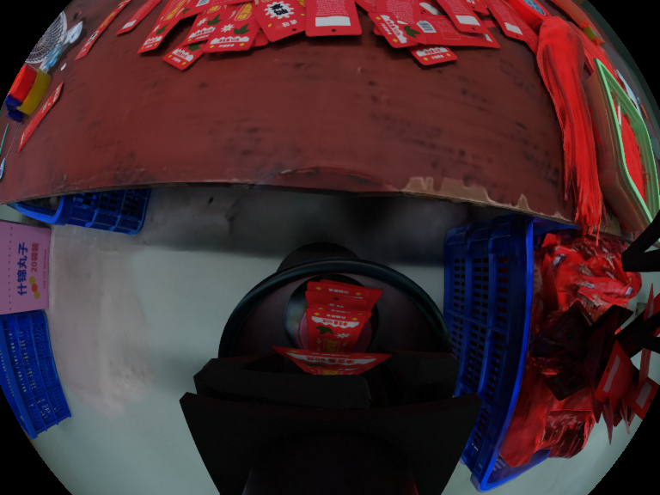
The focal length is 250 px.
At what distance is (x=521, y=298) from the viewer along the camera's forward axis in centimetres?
31.7

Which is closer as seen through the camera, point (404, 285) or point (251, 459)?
point (251, 459)

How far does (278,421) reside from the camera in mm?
61

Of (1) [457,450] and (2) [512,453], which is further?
(2) [512,453]

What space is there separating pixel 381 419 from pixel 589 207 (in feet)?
1.273

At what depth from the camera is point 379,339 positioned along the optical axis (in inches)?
18.06

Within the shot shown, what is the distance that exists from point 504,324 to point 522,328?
81 millimetres

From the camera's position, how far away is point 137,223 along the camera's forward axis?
1.959 ft

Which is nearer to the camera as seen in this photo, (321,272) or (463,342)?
(321,272)

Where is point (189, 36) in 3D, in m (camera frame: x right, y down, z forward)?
(-0.203, -0.305, 0.221)

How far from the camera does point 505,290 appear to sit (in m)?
0.413

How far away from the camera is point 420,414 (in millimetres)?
60

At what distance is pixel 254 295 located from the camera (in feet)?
0.736

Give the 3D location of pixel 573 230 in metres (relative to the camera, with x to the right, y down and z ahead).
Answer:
(0.479, -0.033, 0.314)

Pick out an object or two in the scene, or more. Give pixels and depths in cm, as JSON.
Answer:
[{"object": "red packet", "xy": [314, 360], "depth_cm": 14.1}, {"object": "blue crate", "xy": [469, 239], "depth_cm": 51.8}]

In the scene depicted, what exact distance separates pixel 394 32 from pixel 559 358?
20.83 inches

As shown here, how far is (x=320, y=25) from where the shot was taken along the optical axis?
216mm

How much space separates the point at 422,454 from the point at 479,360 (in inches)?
20.57
